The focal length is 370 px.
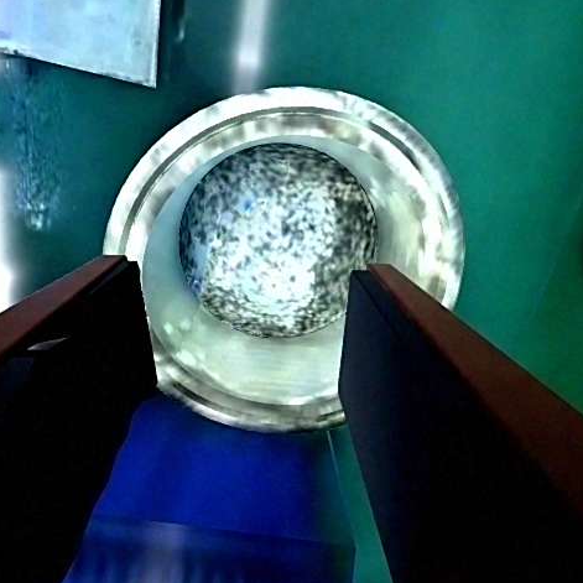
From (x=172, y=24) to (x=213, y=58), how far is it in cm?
1.8

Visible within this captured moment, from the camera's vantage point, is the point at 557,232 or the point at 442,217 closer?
the point at 442,217

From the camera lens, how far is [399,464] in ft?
0.136

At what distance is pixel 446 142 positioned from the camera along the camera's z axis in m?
0.144

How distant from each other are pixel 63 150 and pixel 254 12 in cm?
8.7

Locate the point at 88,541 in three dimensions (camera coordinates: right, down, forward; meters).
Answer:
(-0.056, 0.068, 0.102)

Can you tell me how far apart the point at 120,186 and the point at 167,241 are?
0.037 m

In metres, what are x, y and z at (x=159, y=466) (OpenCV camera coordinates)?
(-0.044, 0.057, 0.122)

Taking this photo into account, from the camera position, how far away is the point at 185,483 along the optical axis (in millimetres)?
118

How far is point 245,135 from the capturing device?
0.298ft

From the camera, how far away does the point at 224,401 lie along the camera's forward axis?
4.60 inches

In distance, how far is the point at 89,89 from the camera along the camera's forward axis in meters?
0.129

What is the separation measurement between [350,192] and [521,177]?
0.228 ft

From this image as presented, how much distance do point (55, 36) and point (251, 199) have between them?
0.089 meters

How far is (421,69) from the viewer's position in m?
0.135

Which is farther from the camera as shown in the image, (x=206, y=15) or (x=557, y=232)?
(x=557, y=232)

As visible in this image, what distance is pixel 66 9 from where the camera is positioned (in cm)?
11.8

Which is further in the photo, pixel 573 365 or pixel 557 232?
pixel 573 365

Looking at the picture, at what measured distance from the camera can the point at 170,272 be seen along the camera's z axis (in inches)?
5.19

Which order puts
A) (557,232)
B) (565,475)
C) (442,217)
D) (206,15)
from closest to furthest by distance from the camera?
(565,475) < (442,217) < (206,15) < (557,232)

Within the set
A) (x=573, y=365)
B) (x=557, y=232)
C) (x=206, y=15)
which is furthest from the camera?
(x=573, y=365)

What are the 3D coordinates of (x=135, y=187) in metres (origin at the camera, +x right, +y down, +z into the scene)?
(-0.040, -0.027, 0.092)

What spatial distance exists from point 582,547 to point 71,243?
0.551ft
